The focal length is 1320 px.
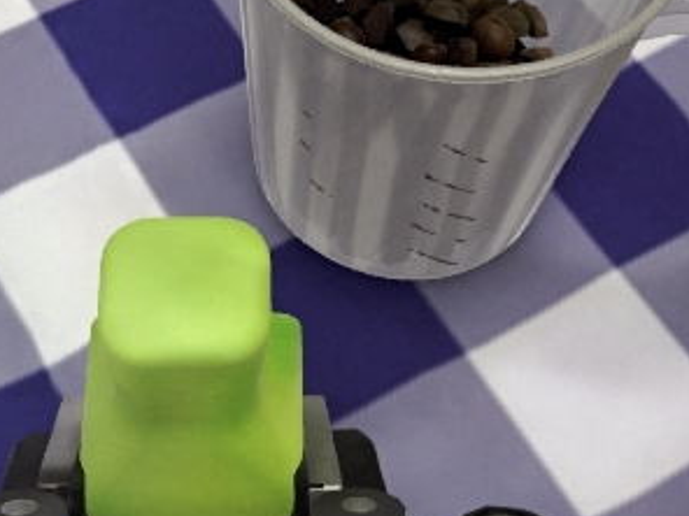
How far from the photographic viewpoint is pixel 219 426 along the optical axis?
0.172 metres

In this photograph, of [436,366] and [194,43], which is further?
[194,43]

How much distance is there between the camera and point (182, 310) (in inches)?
6.06

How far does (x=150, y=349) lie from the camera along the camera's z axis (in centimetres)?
15.1

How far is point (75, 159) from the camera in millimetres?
307

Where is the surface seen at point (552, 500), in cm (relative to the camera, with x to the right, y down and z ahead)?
(4.3, 5.0, 27.5)

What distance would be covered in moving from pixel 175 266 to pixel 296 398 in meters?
0.039

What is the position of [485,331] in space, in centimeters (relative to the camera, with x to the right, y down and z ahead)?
(3.1, 1.6, 29.3)

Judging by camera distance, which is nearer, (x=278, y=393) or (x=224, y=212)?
(x=278, y=393)

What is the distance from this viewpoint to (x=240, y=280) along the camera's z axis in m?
0.157

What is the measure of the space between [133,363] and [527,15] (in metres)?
0.167

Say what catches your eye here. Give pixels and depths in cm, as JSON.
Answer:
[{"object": "clear plastic cup", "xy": [382, 154], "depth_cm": 24.5}]

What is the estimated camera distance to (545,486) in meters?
0.276

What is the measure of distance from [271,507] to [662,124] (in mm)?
177

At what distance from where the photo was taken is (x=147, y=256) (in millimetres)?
157

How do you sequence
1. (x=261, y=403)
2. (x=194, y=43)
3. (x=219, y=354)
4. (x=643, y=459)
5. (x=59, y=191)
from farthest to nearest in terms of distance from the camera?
(x=194, y=43), (x=59, y=191), (x=643, y=459), (x=261, y=403), (x=219, y=354)

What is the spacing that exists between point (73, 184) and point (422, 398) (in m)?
0.094

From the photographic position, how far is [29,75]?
0.317 metres
